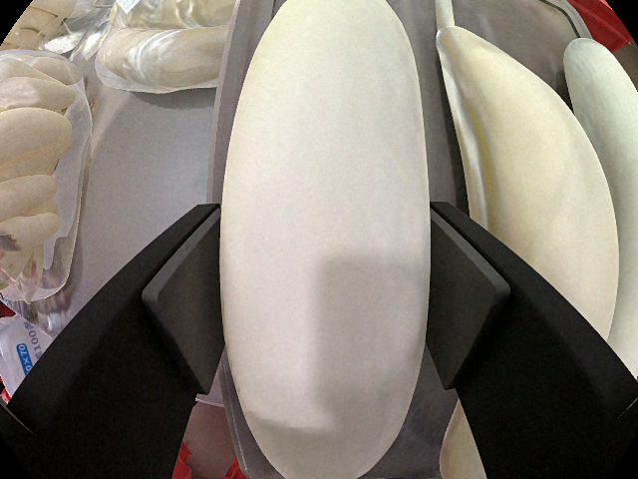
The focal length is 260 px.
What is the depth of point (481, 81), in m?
0.058
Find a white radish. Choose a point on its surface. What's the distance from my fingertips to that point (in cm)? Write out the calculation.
Where the fingertips would meet: pixel (324, 251), depth ~ 6.8 cm
White radish: pixel (306, 119), depth ~ 3.5 cm
Ahead = object depth - fingertip depth = 3.5 - 6.8 = -3.3 cm
Right of the fingertips ~ -0.3 cm
Down from the fingertips ~ -2.1 cm
Total distance = sqrt(ahead**2 + right**2 + down**2) = sqrt((-3.3)**2 + (-0.3)**2 + (-2.1)**2) = 3.9 cm
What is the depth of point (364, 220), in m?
0.034
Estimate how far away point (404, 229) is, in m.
0.036
